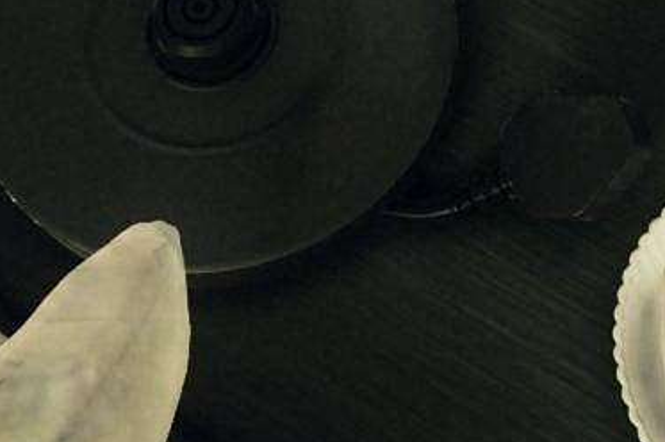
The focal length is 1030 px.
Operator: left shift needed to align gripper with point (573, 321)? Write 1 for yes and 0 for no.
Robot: 0
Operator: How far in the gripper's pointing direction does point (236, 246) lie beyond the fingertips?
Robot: It's 0.131 m.
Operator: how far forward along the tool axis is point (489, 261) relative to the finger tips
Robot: It's 0.143 m.
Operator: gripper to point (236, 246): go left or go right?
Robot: Left.
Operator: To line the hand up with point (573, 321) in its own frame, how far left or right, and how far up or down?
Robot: Move 0.038 m right and 0.084 m down.
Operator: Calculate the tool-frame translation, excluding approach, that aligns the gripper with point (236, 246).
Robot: Move the gripper 0.052 m left and 0.061 m down.
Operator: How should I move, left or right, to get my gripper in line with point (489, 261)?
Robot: Hmm, right.
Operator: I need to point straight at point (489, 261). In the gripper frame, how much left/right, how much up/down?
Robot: The sideways and vertical offset from the gripper's axis to point (489, 261) is 0.015 m right and 0.072 m down.
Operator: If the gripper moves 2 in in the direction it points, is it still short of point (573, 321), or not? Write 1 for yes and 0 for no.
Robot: 1
